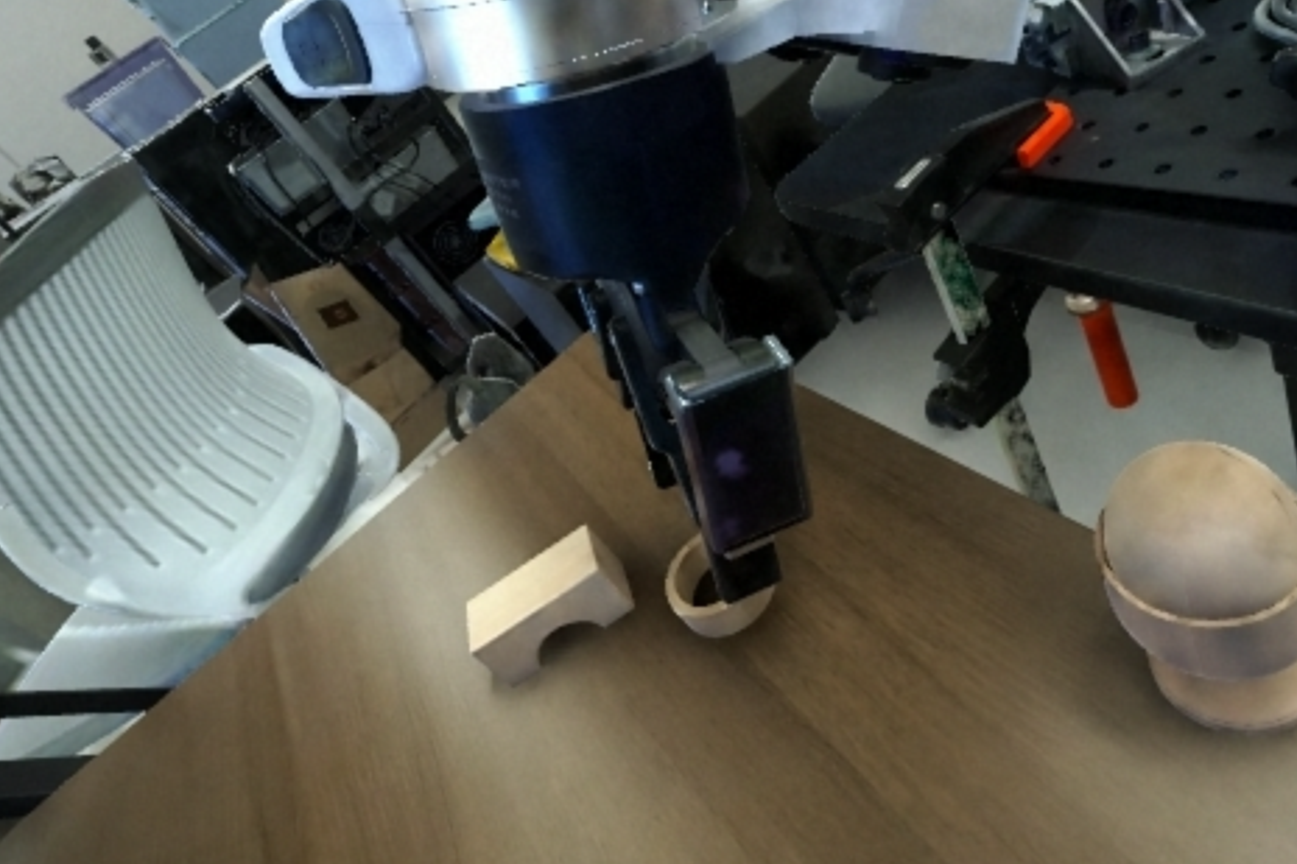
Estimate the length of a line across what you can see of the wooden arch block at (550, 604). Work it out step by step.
Real size ~ 6.8 cm
Edge pixels: (473, 656), (619, 559)
Size in pixels = sqrt((619 - 473)**2 + (656 - 559)**2) = 175 px
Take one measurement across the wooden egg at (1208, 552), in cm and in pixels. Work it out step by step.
Real size ~ 3.9 cm
Edge pixels: (1208, 441), (1208, 620)
Size in pixels = 620 - 441 = 179 px
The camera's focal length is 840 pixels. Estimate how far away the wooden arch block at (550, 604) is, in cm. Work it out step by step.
Depth = focal length * real size / size in pixels = 840 * 6.8 / 175 = 32.6 cm
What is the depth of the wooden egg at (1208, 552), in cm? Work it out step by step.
Depth = focal length * real size / size in pixels = 840 * 3.9 / 179 = 18.3 cm
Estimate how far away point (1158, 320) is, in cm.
125.0
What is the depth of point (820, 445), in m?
0.364
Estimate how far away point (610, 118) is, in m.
0.203
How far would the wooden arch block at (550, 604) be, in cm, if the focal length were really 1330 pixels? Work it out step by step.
Depth = focal length * real size / size in pixels = 1330 * 6.8 / 175 = 51.7 cm
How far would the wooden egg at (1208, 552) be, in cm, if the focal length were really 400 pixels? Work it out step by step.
Depth = focal length * real size / size in pixels = 400 * 3.9 / 179 = 8.7 cm
